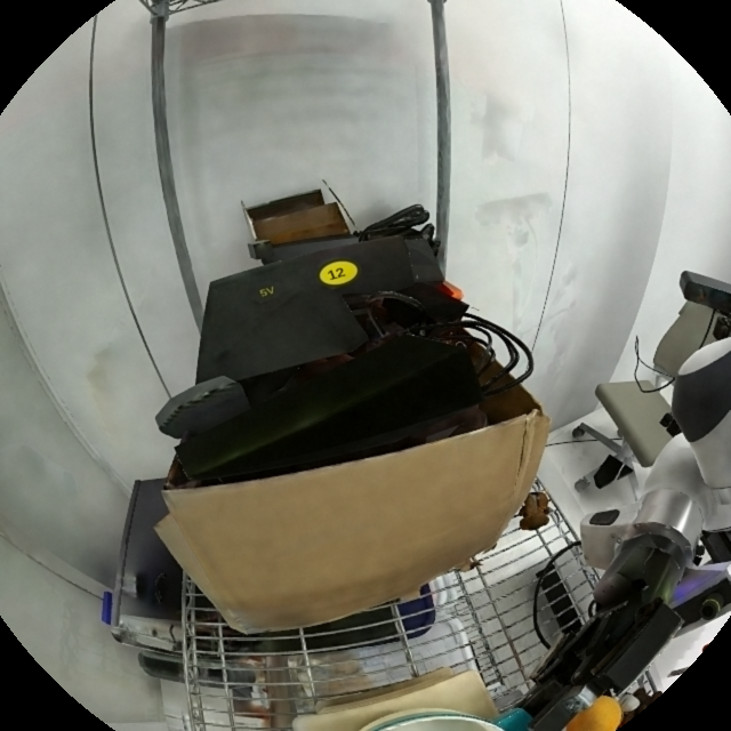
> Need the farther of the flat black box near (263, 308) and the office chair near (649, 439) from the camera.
the office chair
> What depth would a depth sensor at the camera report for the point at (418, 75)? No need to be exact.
approx. 41 cm
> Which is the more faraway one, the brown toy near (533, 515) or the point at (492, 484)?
the brown toy near (533, 515)
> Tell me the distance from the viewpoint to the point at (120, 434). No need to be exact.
approx. 68 cm
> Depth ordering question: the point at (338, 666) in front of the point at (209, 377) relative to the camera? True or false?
false
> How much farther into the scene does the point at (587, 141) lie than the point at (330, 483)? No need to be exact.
approx. 33 cm
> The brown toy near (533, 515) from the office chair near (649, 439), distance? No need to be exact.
approx. 95 cm
